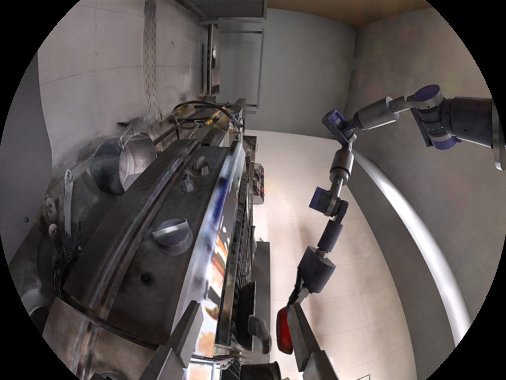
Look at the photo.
Query: What is the projected distance from the fingertips to the frying pan at x=245, y=330 along the approach direction in cm? Reply in plain English.
Result: 14.6 cm ahead.
Query: Up-down offset from the TCP line to the frying pan at x=245, y=330, per the wrist camera in cm? Reply in plain English.
Result: It's 19.5 cm down.
Query: Where is the spot at pixel x=231, y=378 vertically relative to where my hand is pointing, in the wrist camera image in cm? Reply in plain English.
Result: Nudge it 20.2 cm down.
